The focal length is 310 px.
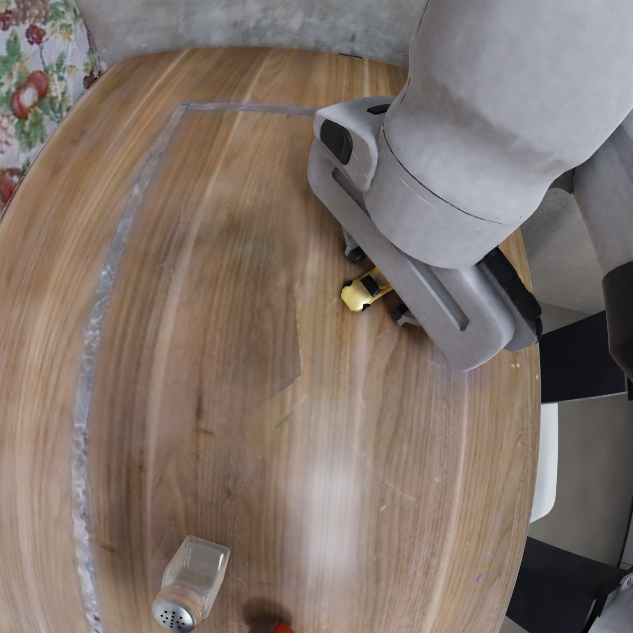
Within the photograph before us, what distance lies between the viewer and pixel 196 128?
33.1 centimetres

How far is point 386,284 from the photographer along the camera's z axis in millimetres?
273

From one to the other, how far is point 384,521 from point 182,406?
0.204m

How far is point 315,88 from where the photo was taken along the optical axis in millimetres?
378

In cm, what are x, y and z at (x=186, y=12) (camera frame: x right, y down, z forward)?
(-23.4, -54.7, 32.5)

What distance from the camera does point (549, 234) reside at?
32.19 inches

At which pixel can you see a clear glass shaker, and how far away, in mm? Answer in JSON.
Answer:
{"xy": [203, 565], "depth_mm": 165}

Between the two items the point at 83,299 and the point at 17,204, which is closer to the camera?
the point at 83,299

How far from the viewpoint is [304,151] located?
0.332 metres

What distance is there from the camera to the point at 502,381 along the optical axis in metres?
0.276

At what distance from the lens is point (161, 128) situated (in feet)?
1.078

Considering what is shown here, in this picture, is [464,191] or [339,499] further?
[339,499]

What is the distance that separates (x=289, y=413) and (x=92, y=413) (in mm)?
187

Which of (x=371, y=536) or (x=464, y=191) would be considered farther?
(x=371, y=536)

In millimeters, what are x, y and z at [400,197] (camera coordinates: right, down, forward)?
(38, -53, 127)

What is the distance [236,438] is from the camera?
237 mm

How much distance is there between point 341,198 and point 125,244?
227 millimetres

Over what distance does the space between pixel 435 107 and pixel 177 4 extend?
0.603 meters

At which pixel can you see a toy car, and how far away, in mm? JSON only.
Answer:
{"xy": [367, 293], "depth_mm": 275}
